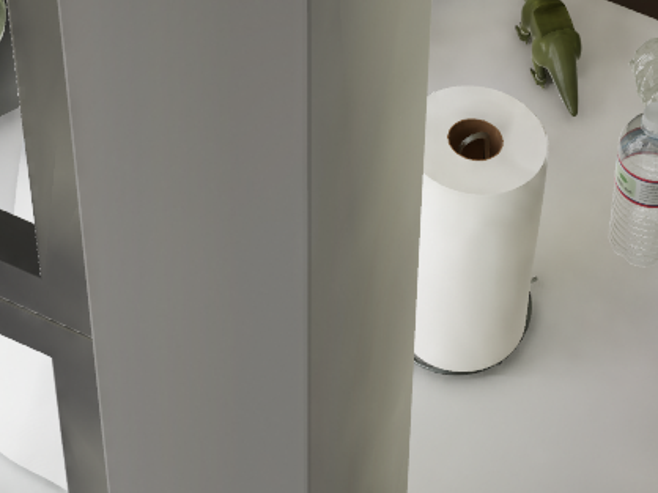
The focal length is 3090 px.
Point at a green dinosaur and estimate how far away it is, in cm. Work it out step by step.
Position in the image: (561, 44)
Edges: (532, 51), (579, 34)
Size in the image = √((579 − 532)² + (51 − 34)²) = 50 px
Physical size ≈ 4.8 cm
Depth = focal length × physical size / size in the image = 3090 × 4.8 / 50 = 296.6 cm
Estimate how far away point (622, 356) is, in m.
2.80
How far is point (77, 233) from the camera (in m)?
1.85
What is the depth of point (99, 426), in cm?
202.9
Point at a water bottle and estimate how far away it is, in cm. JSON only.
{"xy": [650, 205], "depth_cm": 277.6}
